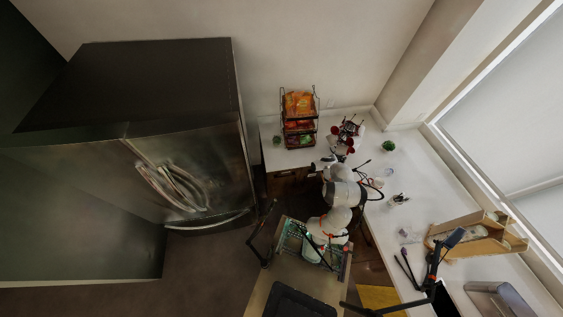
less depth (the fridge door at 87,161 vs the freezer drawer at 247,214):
The fridge door.
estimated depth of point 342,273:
50.3 in.
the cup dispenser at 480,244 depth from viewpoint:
41.0 in.
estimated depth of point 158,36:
45.9 in.
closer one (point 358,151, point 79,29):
Point 79,29.
